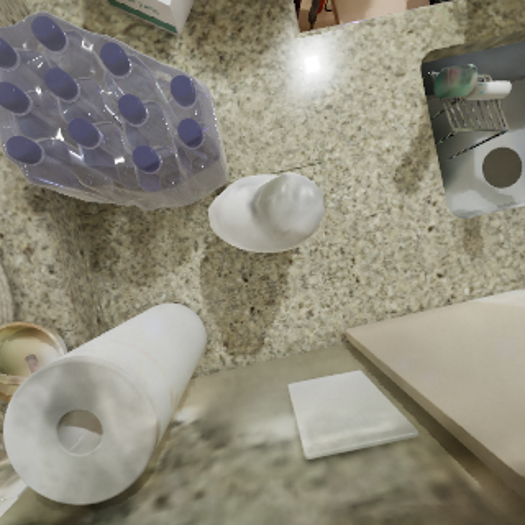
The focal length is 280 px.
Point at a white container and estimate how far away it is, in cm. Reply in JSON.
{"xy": [241, 214], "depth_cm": 35.5}
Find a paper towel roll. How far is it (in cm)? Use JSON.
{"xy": [105, 419], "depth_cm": 25.3}
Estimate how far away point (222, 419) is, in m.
0.381
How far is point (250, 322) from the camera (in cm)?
54.0
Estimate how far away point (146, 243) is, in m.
0.530
